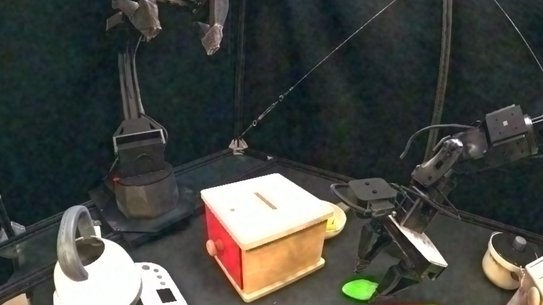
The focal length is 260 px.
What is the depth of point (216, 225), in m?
0.360
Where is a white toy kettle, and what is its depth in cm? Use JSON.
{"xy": [104, 296], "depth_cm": 22.3}
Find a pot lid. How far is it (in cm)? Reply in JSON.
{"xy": [520, 250], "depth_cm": 29.9}
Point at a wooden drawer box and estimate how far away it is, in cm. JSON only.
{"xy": [275, 232], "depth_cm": 30.9}
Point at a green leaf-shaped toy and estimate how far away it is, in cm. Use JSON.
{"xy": [360, 293], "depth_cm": 34.3}
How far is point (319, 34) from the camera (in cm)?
62.8
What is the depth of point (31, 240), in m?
0.363
